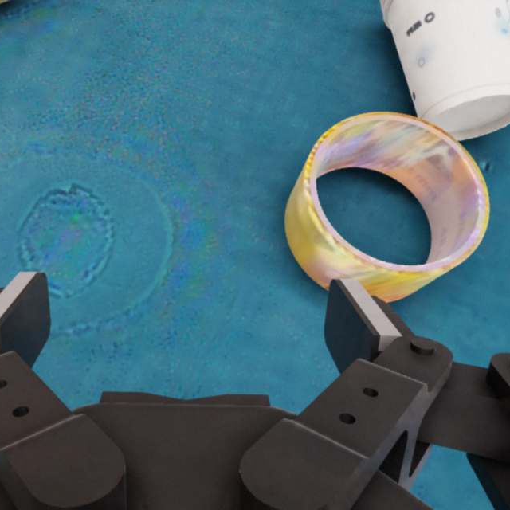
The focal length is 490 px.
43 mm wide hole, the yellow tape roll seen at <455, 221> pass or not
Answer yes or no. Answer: no
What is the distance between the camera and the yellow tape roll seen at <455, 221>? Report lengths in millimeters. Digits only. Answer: 256
